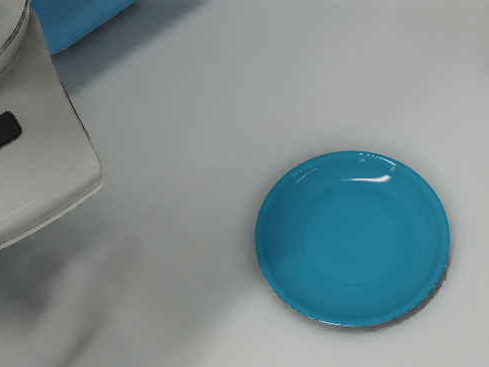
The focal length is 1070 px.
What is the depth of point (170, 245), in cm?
57.5
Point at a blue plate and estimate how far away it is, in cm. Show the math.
Location: (385, 262)
Edges: (254, 238), (449, 238)
Size in the image = 449 - 254 = 195 px
Actual size ≈ 10.0 cm
Distance = focal length · actual size / size in the image = 1070 · 10.0 / 195 = 54.9 cm
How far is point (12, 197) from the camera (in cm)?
37.2
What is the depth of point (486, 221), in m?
0.557
